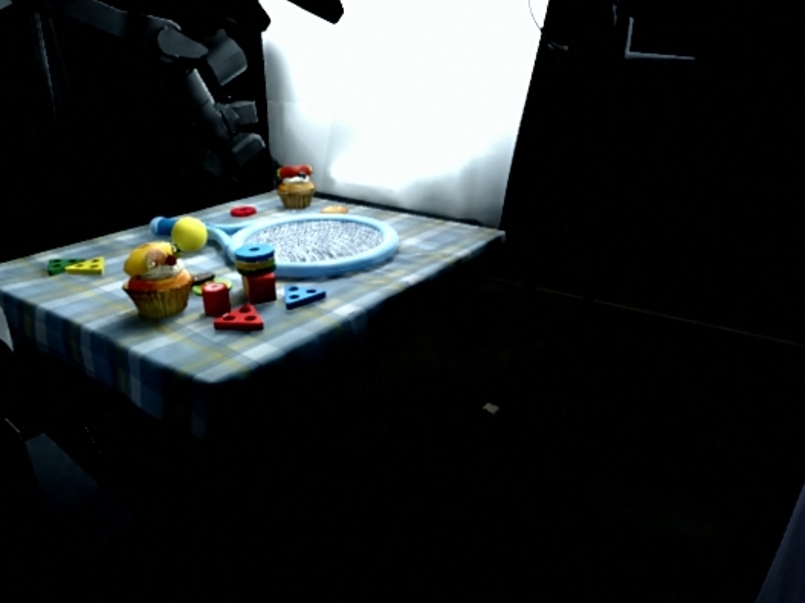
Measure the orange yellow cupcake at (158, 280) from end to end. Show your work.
Actual span ≈ 8.0 cm
Edges: (158, 242), (158, 318)
Span in pixels = 318 - 242 = 76 px
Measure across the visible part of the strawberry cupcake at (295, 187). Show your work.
Actual span ≈ 7.1 cm
Edges: (294, 166), (298, 209)
Span in pixels = sqrt((298 - 294)^2 + (209 - 166)^2) = 43 px
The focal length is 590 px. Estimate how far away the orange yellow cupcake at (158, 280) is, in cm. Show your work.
Depth = focal length * actual span / span in pixels = 590 * 8.0 / 76 = 62.1 cm
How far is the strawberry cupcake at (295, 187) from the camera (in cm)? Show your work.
Depth = focal length * actual span / span in pixels = 590 * 7.1 / 43 = 97.4 cm
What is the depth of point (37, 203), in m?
1.16
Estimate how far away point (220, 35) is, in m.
0.87
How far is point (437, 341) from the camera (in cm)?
213.3
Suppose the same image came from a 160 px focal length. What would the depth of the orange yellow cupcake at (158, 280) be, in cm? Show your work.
Depth = focal length * actual span / span in pixels = 160 * 8.0 / 76 = 16.8 cm
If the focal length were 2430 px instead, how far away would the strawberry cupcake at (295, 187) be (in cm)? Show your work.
Depth = focal length * actual span / span in pixels = 2430 * 7.1 / 43 = 401.2 cm
